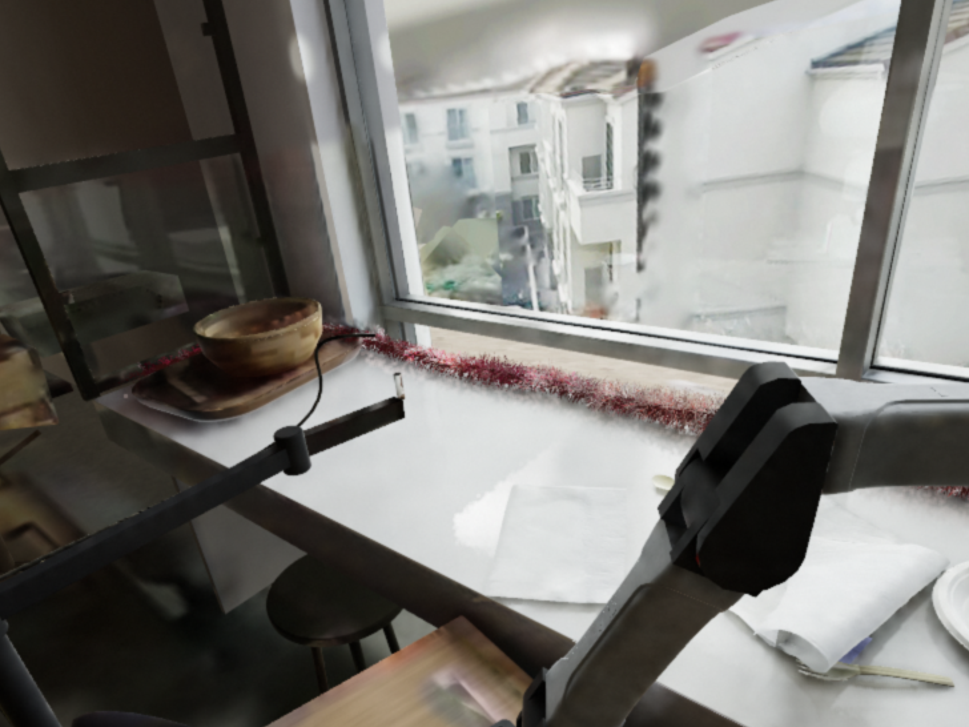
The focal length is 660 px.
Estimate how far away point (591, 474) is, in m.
1.108
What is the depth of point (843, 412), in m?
0.375
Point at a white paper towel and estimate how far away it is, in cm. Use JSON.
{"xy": [574, 535], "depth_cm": 96.5}
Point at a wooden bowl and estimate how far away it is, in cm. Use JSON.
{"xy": [256, 344], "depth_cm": 160.0}
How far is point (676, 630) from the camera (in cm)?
47.3
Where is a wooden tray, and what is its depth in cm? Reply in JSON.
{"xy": [197, 396], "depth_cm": 163.0}
